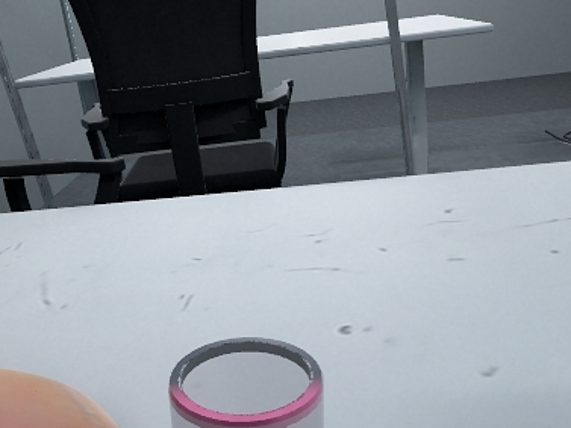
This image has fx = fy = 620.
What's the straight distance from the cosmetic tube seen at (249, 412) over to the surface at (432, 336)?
21 centimeters.
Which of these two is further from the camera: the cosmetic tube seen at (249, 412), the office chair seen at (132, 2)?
The office chair.
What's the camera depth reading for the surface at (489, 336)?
26 centimeters.
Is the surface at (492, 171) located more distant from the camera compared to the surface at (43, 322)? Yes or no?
Yes.
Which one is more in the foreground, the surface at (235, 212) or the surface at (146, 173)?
The surface at (235, 212).
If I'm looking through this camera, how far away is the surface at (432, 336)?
26 centimeters.
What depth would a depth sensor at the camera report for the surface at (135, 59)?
153 centimeters.
